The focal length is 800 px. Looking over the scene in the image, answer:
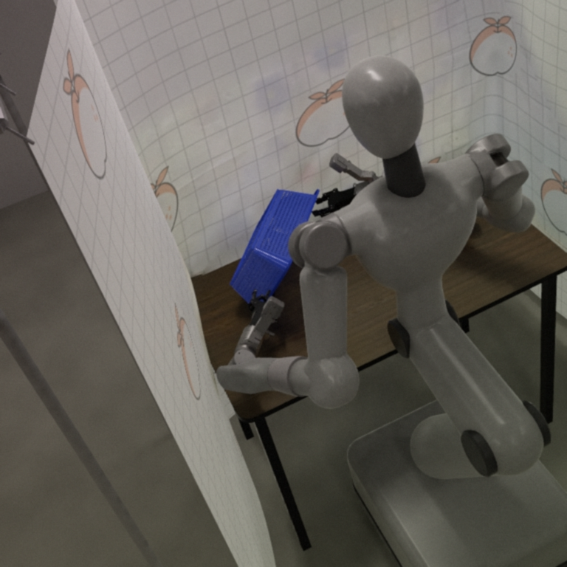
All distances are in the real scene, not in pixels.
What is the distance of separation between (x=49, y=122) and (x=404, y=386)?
205.5cm

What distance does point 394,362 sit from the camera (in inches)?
119.64

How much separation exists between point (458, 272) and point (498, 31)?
79.8cm

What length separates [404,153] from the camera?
5.367ft

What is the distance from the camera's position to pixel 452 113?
2.611 meters

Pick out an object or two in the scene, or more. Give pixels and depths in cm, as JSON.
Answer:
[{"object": "white panel", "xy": [146, 296], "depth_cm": 149.9}]

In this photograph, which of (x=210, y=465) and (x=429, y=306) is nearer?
(x=210, y=465)

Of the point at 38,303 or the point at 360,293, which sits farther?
the point at 38,303

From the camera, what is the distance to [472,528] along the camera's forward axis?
2.185 meters

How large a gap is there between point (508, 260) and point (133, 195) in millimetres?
1135

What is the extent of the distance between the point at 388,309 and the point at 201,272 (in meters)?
0.623

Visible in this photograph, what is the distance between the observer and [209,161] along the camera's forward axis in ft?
7.526

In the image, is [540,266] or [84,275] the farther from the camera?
[84,275]

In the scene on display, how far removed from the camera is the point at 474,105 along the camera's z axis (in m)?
2.633

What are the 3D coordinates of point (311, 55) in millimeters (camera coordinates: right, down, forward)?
(78, -644, 2274)

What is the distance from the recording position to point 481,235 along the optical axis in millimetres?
2348

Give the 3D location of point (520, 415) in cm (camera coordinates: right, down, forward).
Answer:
(51.6, 28.7, 175.1)

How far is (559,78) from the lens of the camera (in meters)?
2.322
